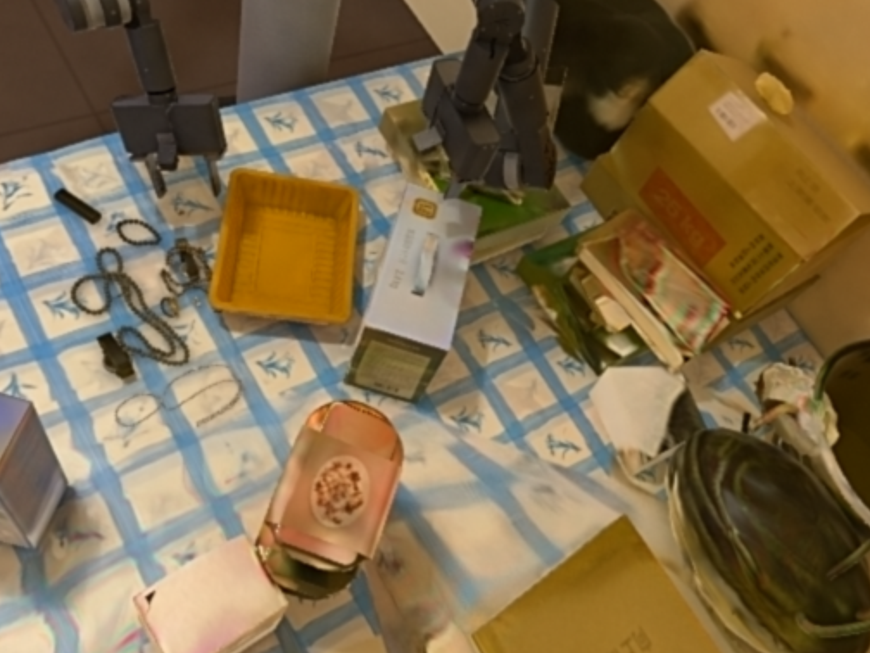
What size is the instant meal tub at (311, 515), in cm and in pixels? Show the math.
Physical span ~ 20.9 cm
Edge pixels: (309, 564), (367, 404)
Span in the image = sqrt((367 - 309)**2 + (564 - 404)**2) = 170 px
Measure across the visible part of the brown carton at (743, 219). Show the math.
Physical span ~ 48.0 cm
Edge pixels: (645, 105), (804, 290)
Span in the image = sqrt((804 - 645)**2 + (290 - 105)**2) = 244 px
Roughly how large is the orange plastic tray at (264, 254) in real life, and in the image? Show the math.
Physical span ~ 21.7 cm
Edge pixels: (219, 237), (355, 259)
Span in the image = sqrt((355 - 219)**2 + (259 - 237)**2) = 138 px
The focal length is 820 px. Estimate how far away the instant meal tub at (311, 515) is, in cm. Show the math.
Depth = focal length * physical span / span in the image = 820 * 20.9 / 170 = 100.8 cm
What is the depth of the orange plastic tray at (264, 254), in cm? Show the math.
Depth = focal length * physical span / span in the image = 820 * 21.7 / 138 = 128.9 cm
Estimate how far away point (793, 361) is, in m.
1.489
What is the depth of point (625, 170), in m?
1.567
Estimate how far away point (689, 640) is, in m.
1.228
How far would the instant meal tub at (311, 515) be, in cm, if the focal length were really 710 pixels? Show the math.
Depth = focal length * physical span / span in the image = 710 * 20.9 / 170 = 87.3 cm
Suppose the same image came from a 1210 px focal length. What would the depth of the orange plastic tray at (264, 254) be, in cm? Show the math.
Depth = focal length * physical span / span in the image = 1210 * 21.7 / 138 = 190.3 cm
